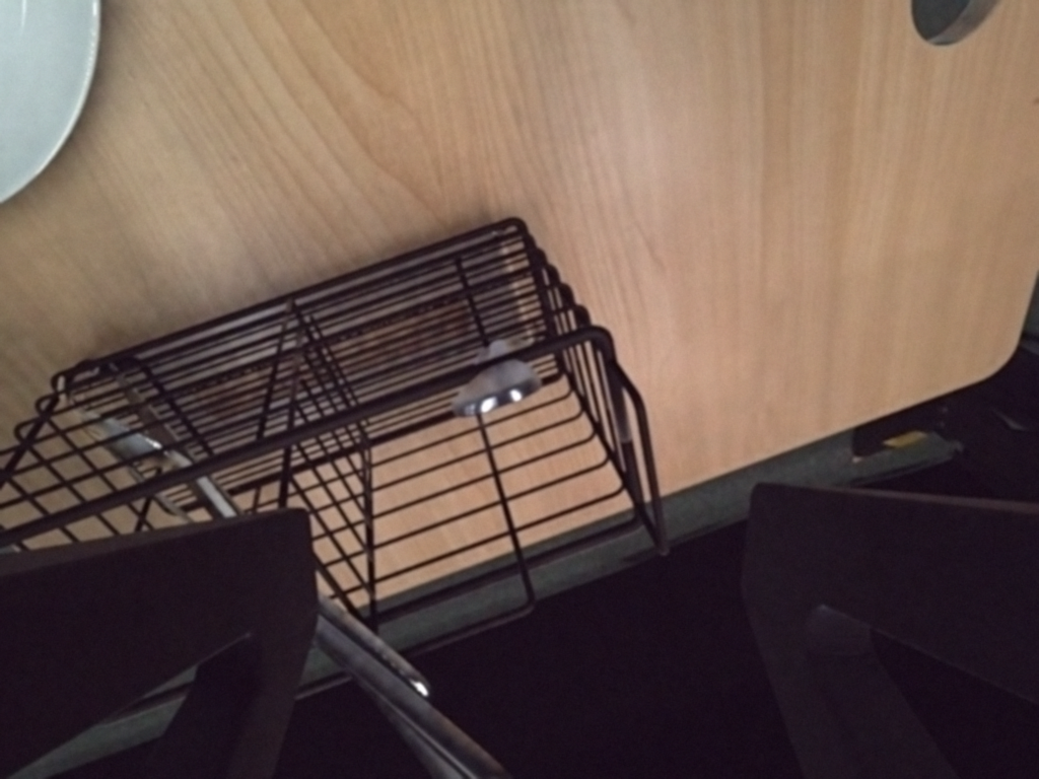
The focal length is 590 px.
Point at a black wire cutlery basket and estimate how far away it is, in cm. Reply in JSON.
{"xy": [435, 384], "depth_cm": 15.6}
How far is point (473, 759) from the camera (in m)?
0.15
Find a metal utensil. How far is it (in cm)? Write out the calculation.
Location: (493, 382)
Opposite edges: (451, 403), (535, 372)
Size in the image = sqrt((535 - 451)**2 + (403 - 372)**2) = 90 px
Physical size ~ 1.5 cm
Distance = focal length * physical size / size in the image = 590 * 1.5 / 90 = 9.8 cm
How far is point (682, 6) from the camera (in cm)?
23.9
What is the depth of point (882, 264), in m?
0.33
